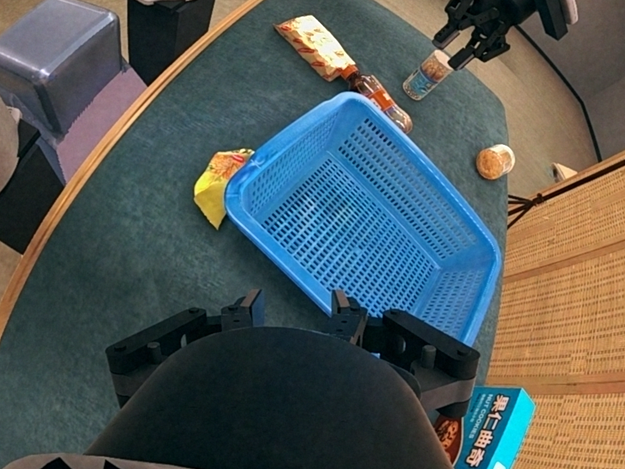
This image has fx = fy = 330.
Who's farther from the camera here, the spot at <279, 283> or the jar at <495, 156>?
The jar at <495, 156> lies farther out.
Who's farther from the camera here, the spot at <32, 383> or the spot at <333, 229>?
The spot at <333, 229> lies farther out.
Who's farther from the camera here, the spot at <365, 227> or the blue basket at <328, 118>?
The spot at <365, 227> lies farther out.
Who's farther from the camera here, the spot at <36, 178> or the spot at <375, 348>?
The spot at <36, 178> lies farther out.
